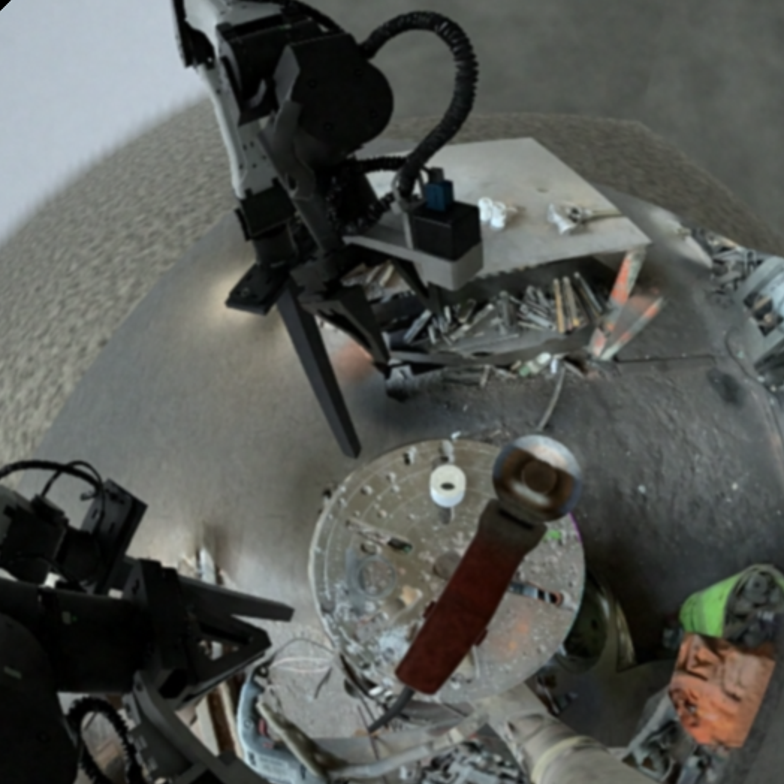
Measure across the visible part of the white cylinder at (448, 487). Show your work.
True span: about 4.2 cm
Edges: (448, 465), (448, 507)
Span in pixels = 507 - 465 = 42 px
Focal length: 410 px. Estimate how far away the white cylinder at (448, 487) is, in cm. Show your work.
Depth = focal length * true span / span in pixels = 410 * 4.2 / 42 = 41.0 cm
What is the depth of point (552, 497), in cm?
33.9
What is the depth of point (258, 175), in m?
0.432
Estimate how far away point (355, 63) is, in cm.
15.8
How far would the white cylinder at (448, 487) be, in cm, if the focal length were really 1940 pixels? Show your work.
Depth = focal length * true span / span in pixels = 1940 * 4.2 / 42 = 194.0 cm
